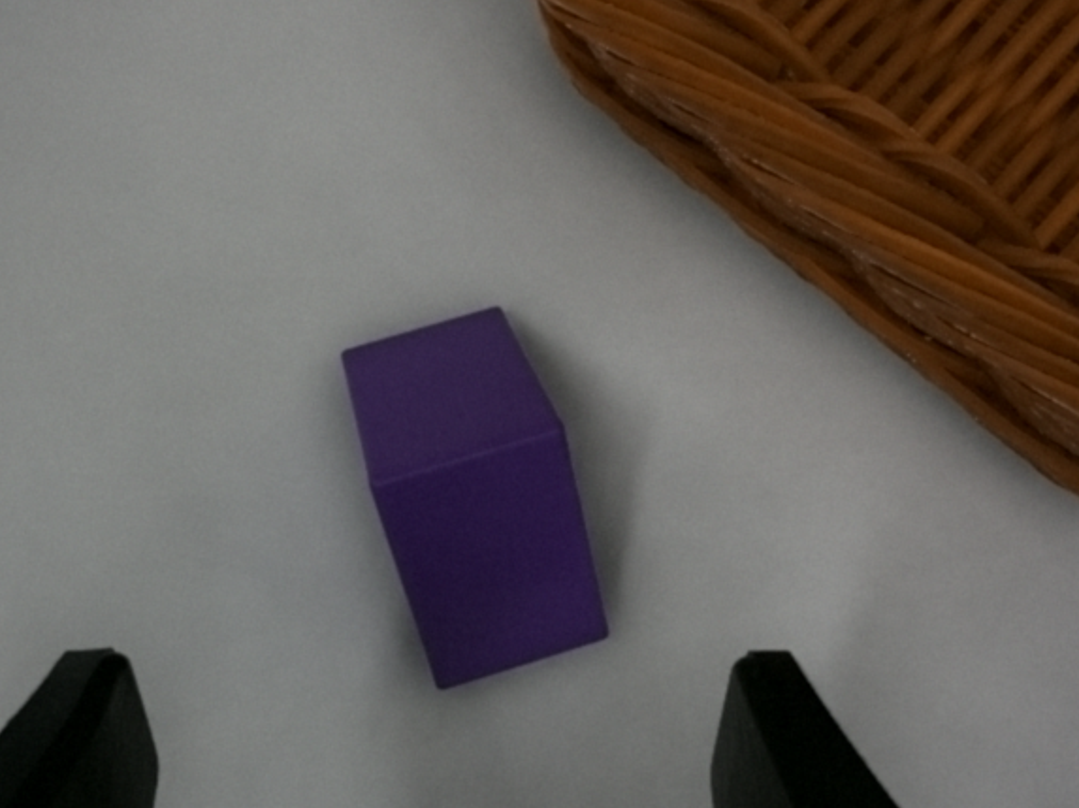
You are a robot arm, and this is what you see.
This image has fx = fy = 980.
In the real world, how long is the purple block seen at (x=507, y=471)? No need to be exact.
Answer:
6 cm
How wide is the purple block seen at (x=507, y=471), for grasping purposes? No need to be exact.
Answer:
3 cm
